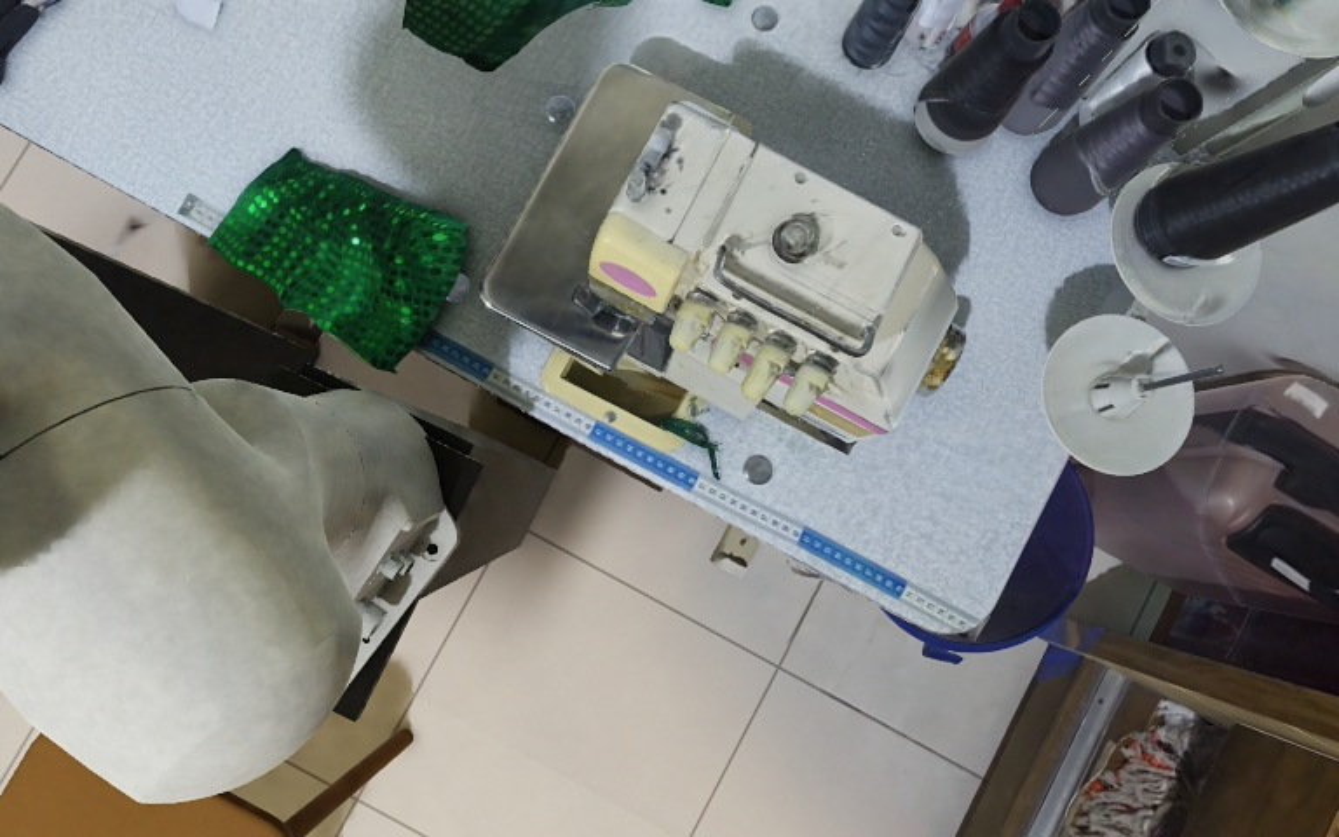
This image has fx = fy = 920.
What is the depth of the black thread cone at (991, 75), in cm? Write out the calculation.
Physical span ≈ 5.9 cm
Edges: (963, 47), (1017, 100)
Apparent span = √((1017 - 963)² + (100 - 47)²) = 76 px
Distance = focal length · physical span / apparent span = 920 · 5.9 / 76 = 71.4 cm
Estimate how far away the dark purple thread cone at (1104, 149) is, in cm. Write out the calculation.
Physical span ≈ 16.3 cm
Edges: (1038, 202), (1191, 80)
Apparent span = √((1191 - 1038)² + (202 - 80)²) = 196 px
Distance = focal length · physical span / apparent span = 920 · 16.3 / 196 = 76.5 cm
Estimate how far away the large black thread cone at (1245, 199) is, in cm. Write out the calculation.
Physical span ≈ 6.3 cm
Edges: (1231, 155), (1259, 240)
Apparent span = √((1259 - 1231)² + (240 - 155)²) = 89 px
Distance = focal length · physical span / apparent span = 920 · 6.3 / 89 = 65.1 cm
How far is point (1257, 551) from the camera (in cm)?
105.1
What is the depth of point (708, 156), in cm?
59.5
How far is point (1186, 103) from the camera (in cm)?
67.9
